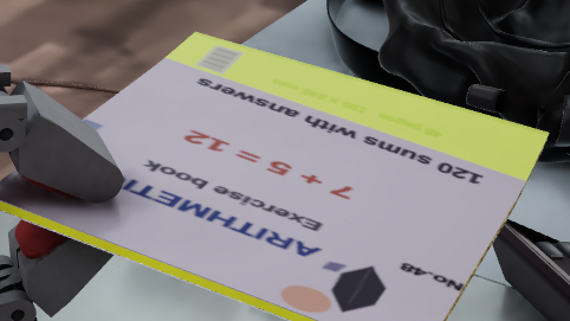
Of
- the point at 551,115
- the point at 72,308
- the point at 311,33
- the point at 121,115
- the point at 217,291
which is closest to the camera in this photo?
the point at 217,291

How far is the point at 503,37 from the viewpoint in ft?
4.34

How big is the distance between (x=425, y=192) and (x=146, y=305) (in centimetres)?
24.6

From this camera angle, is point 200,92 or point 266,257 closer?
point 266,257

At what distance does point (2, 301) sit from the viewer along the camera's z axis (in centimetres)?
77.6

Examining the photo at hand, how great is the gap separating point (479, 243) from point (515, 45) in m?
0.51

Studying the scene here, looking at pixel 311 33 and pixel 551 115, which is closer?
pixel 551 115

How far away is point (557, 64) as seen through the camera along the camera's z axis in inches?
48.67

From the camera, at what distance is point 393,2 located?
1.33 m

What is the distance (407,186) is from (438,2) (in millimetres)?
496

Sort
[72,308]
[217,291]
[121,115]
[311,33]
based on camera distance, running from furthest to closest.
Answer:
1. [311,33]
2. [72,308]
3. [121,115]
4. [217,291]

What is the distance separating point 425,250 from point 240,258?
9.1 centimetres

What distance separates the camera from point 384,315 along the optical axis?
74.0 cm

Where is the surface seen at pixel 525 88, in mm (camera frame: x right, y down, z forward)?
(163, -49, 1246)

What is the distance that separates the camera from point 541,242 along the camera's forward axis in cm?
110.1

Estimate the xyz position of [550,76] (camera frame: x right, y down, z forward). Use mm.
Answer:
(179, -57, 1237)

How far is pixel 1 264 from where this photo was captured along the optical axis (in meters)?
0.80

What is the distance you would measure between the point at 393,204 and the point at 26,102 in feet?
0.62

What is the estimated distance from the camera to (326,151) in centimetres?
87.2

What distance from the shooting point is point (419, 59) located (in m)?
1.28

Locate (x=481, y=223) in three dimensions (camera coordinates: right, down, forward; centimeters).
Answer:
(9.0, 2.9, 84.0)

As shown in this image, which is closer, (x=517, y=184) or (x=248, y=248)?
(x=248, y=248)

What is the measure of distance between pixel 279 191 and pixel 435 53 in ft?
1.56
